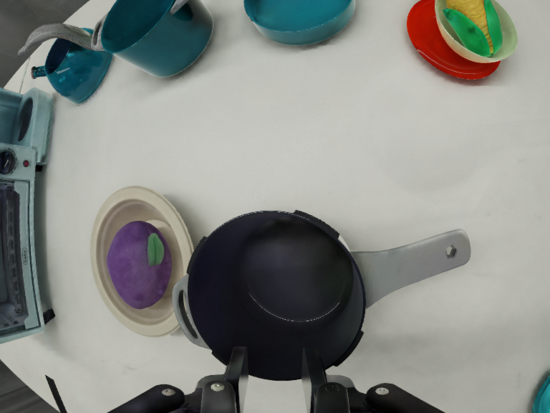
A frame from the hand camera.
The teal pot @ (187, 31) and the teal kettle @ (72, 72) are 205 millimeters apart.
The camera is separated from the teal kettle @ (72, 72) by 292 millimeters.
Seen from the camera, the black pot @ (266, 297) lies at a depth of 249 millimeters.
From where the picture was taken, the teal pot @ (187, 31) is about 238 millimeters away.
The range from the camera to the purple toy @ (134, 279) is 229 millimeters.
The point at (113, 125) appears at a camera distance of 322 millimeters.
